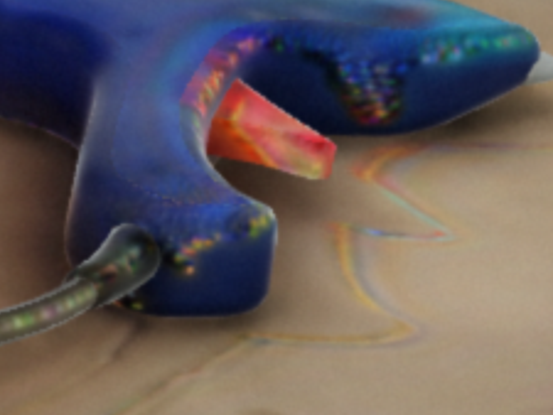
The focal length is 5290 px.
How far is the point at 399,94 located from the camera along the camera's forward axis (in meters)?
1.007

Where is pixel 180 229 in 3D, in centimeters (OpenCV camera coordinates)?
(-1.7, 0.4, 92.1)

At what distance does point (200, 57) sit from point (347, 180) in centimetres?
3.9

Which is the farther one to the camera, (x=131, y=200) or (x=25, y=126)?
(x=25, y=126)

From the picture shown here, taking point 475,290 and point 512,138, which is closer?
point 475,290

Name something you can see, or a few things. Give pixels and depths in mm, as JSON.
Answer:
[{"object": "blue glue gun", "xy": [138, 50], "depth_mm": 975}]

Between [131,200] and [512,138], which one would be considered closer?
[131,200]

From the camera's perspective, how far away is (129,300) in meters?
0.926

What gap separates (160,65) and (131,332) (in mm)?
67

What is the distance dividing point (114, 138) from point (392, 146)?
86 millimetres

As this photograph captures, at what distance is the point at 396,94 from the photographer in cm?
100.7

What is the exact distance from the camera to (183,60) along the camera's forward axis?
974 mm

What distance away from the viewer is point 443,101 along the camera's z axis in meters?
1.013

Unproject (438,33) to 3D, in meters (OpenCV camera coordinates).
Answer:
(0.031, -0.033, 1.010)

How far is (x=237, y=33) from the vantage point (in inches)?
38.97

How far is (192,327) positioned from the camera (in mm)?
929

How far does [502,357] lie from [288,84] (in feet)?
0.287

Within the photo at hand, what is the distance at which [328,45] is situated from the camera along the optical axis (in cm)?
100.0
